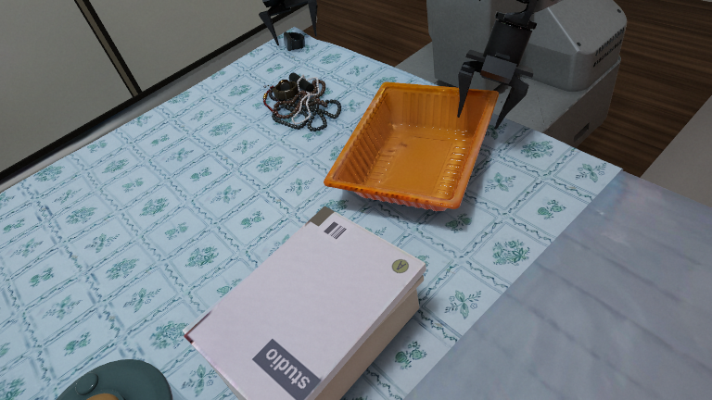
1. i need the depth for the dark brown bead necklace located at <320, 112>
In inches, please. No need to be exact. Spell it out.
thirty-eight inches
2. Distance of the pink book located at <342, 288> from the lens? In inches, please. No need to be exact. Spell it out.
twenty-two inches
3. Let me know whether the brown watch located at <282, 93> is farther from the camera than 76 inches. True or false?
false
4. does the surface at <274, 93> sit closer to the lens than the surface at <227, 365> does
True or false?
false
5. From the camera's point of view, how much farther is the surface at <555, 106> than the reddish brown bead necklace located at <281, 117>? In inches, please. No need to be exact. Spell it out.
nine inches
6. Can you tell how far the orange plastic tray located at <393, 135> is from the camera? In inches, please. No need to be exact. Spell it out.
thirty-five inches
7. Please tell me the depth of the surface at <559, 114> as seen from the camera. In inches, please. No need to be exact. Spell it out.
forty-six inches
